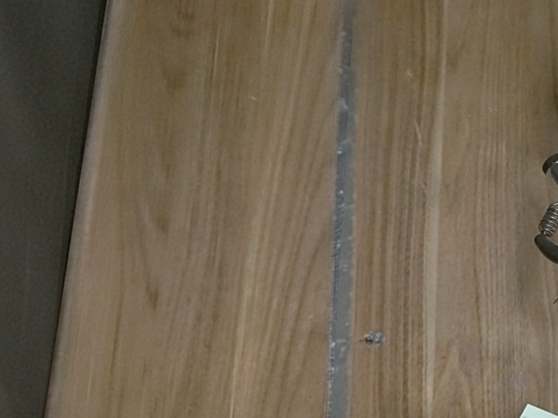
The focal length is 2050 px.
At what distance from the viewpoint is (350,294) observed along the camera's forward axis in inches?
72.17

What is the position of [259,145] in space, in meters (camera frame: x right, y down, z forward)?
(-0.018, -0.060, 1.946)

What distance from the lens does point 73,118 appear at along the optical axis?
2023mm

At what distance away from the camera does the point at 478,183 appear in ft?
6.149

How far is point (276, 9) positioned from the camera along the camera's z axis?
6.683 ft

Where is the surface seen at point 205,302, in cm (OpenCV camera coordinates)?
(-6.6, 8.5, 185.8)

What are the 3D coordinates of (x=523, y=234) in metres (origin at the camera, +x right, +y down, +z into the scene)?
(0.219, 0.023, 1.834)

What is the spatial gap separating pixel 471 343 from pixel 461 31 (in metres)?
0.348

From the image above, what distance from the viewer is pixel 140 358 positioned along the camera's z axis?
1.838 m

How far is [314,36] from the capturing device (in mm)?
2009

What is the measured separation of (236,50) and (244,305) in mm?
296

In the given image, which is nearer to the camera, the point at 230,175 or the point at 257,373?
the point at 257,373

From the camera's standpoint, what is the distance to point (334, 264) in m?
1.855

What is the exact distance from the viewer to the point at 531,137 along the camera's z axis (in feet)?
6.207

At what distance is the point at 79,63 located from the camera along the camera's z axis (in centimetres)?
206.2

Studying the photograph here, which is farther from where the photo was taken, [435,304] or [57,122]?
[57,122]

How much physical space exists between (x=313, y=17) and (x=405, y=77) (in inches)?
4.89

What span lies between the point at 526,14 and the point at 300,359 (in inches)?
16.64

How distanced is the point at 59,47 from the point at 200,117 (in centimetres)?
15.8

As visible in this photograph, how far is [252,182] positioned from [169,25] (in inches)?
8.72
